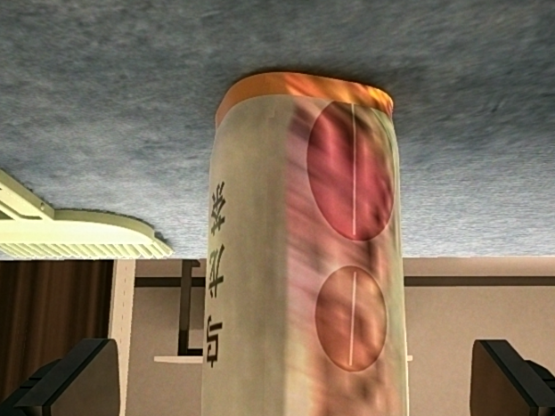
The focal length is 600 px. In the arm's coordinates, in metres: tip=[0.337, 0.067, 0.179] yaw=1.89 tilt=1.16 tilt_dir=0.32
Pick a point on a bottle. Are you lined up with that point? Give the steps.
Bottle: at (291, 202)
Going straight down, the gripper lands at: (296, 24)
Error right in the image: about -0.002 m
Error up in the image: about -0.024 m
Image right, in the arm's axes = (cos(yaw), sin(yaw)) = (cos(1.89), sin(1.89)) = (-0.314, 0.949)
Image up, in the arm's axes = (-sin(yaw), cos(yaw)) = (-0.949, -0.314)
Move = error right * image right + error up * image up = -0.002 * (-0.314, 0.949) + (-0.024) * (-0.949, -0.314) = (0.023, 0.006) m
Goal = tip + move = (0.337, 0.067) + (0.023, 0.006) = (0.360, 0.073) m
Length of the move = sqrt(0.023^2 + 0.006^2) = 0.024 m
Lined up (within 0.02 m)? 0.024 >= 0.02, so no
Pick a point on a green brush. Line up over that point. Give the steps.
Green brush: at (106, 235)
Going straight down, the gripper lands at: (296, 24)
Error right in the image: about -0.132 m
Error up in the image: about -0.239 m
Image right, in the arm's axes = (cos(yaw), sin(yaw)) = (cos(1.89), sin(1.89)) = (-0.314, 0.949)
Image up, in the arm's axes = (-sin(yaw), cos(yaw)) = (-0.949, -0.314)
Move = error right * image right + error up * image up = -0.132 * (-0.314, 0.949) + (-0.239) * (-0.949, -0.314) = (0.268, -0.050) m
Goal = tip + move = (0.337, 0.067) + (0.268, -0.050) = (0.605, 0.017) m
Length of the move = sqrt(0.268^2 + (-0.050)^2) = 0.273 m
Lined up before the move (within 0.02 m)? 0.273 >= 0.02, so no
